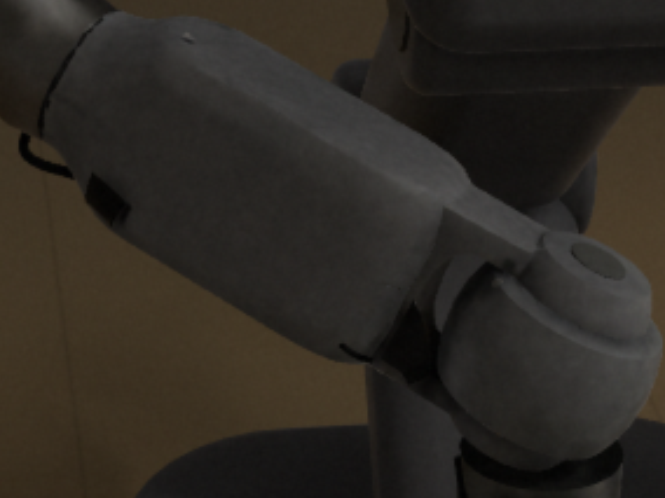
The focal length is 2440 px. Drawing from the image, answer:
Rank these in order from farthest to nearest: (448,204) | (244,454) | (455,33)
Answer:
(244,454) → (455,33) → (448,204)

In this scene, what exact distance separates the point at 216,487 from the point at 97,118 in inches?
38.99

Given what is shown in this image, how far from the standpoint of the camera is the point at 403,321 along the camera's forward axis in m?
1.078

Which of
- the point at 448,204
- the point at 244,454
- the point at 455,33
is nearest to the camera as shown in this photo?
the point at 448,204

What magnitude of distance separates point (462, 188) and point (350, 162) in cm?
5.4

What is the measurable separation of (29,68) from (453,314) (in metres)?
0.220

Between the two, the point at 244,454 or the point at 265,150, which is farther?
the point at 244,454

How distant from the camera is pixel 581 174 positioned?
1.880 m

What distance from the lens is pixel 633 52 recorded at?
58.08 inches

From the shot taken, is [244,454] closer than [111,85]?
No

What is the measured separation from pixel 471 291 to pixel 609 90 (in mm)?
532

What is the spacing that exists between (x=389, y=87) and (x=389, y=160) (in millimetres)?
624

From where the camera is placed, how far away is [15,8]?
1.093m

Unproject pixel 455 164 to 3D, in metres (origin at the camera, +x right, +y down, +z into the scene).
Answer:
(0.055, -0.038, 1.097)

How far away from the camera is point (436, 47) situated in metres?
1.457

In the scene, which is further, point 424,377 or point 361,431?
point 361,431

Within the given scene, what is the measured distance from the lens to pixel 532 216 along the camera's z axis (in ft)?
6.148

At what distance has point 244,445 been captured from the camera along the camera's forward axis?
2.110 metres

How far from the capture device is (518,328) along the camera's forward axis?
1.045 m

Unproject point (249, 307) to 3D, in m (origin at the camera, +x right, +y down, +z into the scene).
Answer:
(-0.037, 0.026, 1.094)

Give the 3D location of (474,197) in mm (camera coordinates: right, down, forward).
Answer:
(62, -23, 1081)

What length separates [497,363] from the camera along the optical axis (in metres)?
1.048

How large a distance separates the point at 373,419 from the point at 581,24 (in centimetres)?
53.4
